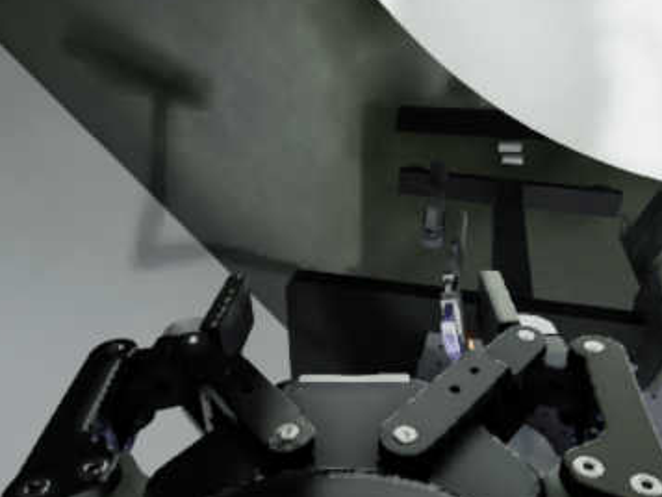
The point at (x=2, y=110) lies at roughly 1.6 m from the camera.
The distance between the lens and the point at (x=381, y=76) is 1.4 m.
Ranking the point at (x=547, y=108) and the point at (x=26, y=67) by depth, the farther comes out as the point at (x=26, y=67).
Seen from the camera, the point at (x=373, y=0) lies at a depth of 1.3 m.
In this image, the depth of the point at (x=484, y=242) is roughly 1.6 m.
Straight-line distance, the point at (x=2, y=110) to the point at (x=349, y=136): 1.0 m.
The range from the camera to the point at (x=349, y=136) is 1.6 m.
